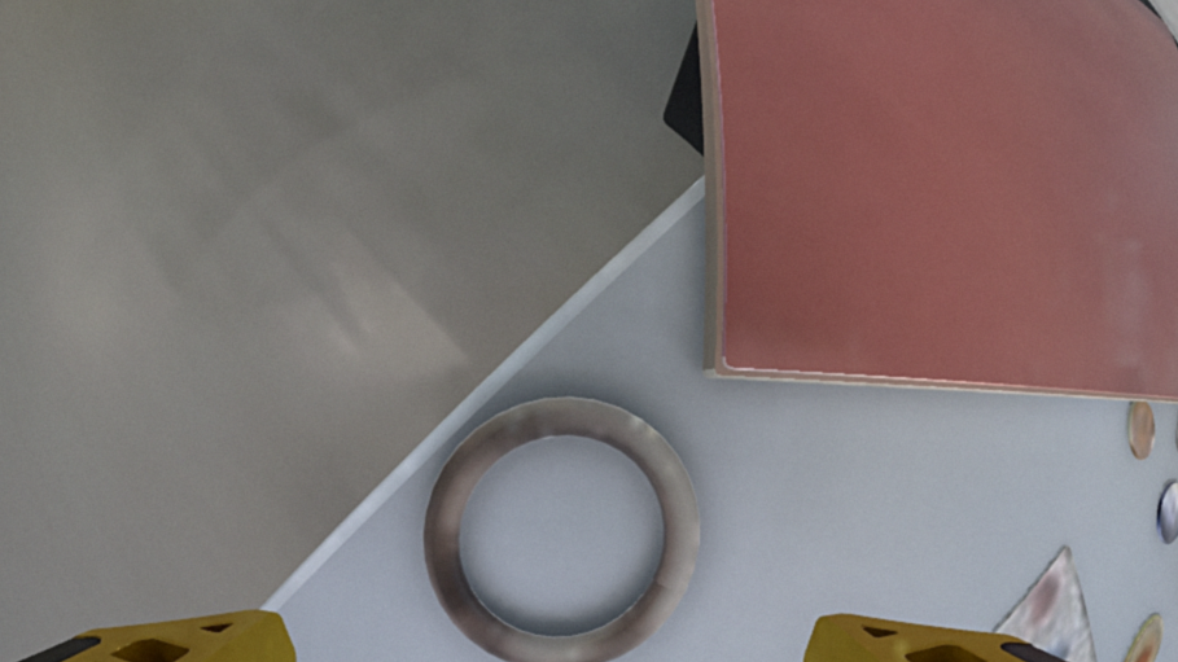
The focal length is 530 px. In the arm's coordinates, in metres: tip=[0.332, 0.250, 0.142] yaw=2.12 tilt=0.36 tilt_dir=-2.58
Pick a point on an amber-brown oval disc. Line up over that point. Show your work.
Amber-brown oval disc: at (1138, 421)
Spot straight below the gripper: (553, 559)
Offset right in the picture ≈ 0.250 m
Offset up in the picture ≈ 0.029 m
Picture right, in the arm's axes = (cos(yaw), sin(yaw)) = (cos(2.12), sin(2.12)) = (-0.522, 0.853)
Picture up, in the arm's axes = (-sin(yaw), cos(yaw)) = (-0.853, -0.522)
Move = offset right · picture right + offset up · picture up = 0.250 · (-0.522, 0.853) + 0.029 · (-0.853, -0.522) = (-0.155, 0.198) m
Target = tip + move = (0.332, 0.250) + (-0.155, 0.198) = (0.177, 0.448) m
Distance to move = √((-0.155)² + 0.198²) = 0.251 m
Lined up before the move (within 0.02 m)? 0.251 ≥ 0.02, so no
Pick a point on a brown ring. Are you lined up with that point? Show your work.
Brown ring: at (465, 613)
Spot straight below the gripper: (553, 559)
Offset right in the picture ≈ -0.023 m
Offset up in the picture ≈ -0.012 m
Picture right, in the arm's axes = (cos(yaw), sin(yaw)) = (cos(2.12), sin(2.12)) = (-0.522, 0.853)
Picture up, in the arm's axes = (-sin(yaw), cos(yaw)) = (-0.853, -0.522)
Move = offset right · picture right + offset up · picture up = -0.023 · (-0.522, 0.853) + (-0.012) · (-0.853, -0.522) = (0.022, -0.013) m
Target = tip + move = (0.332, 0.250) + (0.022, -0.013) = (0.354, 0.237) m
Distance to move = √(0.022² + (-0.013)²) = 0.026 m
Lined up (within 0.02 m)? 0.026 ≥ 0.02, so no
